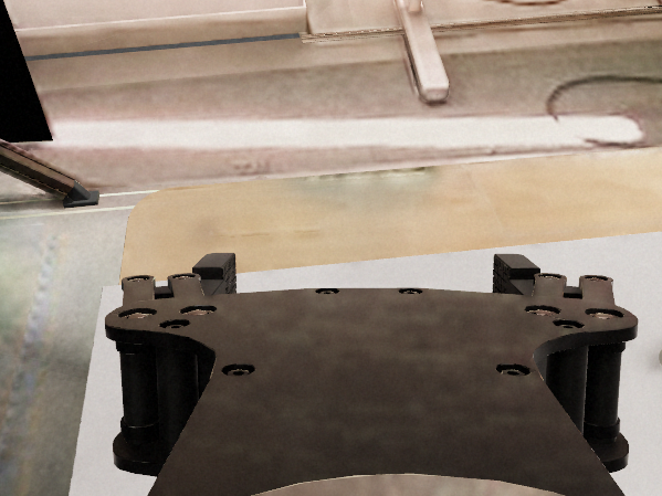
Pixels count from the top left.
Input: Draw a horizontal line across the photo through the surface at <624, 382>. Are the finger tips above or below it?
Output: Above
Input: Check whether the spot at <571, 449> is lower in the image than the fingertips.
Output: Yep
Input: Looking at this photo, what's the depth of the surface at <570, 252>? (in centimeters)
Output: About 42.9 cm
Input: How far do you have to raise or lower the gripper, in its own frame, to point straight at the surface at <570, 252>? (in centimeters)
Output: 3.9 cm down
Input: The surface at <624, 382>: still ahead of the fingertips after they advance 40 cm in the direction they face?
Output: Nope
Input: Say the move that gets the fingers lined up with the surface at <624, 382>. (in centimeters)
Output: 14.2 cm to the right and 9.6 cm down
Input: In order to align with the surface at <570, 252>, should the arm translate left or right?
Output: Right
